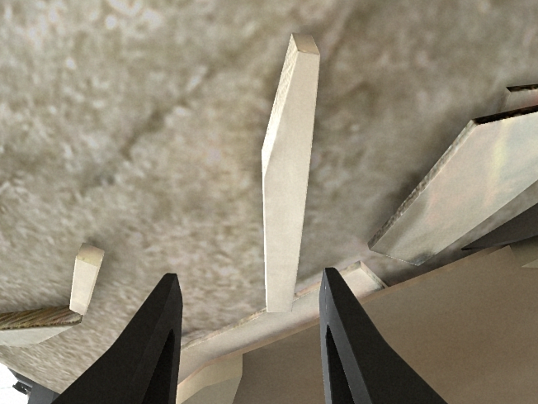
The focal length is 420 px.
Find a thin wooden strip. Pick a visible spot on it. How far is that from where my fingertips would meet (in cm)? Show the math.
Where the fingertips would meet: pixel (249, 284), depth ~ 11.4 cm
Thin wooden strip: pixel (289, 198), depth ~ 13.4 cm
Forward = object depth - fingertip depth = 13.4 - 11.4 = 2.0 cm
Right of the fingertips ~ 1.2 cm
Down from the fingertips ~ -2.3 cm
Total distance = sqrt(forward**2 + right**2 + down**2) = sqrt(2.0**2 + 1.2**2 + (-2.3)**2) = 3.3 cm
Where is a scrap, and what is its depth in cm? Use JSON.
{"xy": [83, 291], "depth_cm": 17.8}
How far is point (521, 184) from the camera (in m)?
0.142
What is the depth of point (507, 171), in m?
0.137
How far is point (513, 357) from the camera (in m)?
0.242
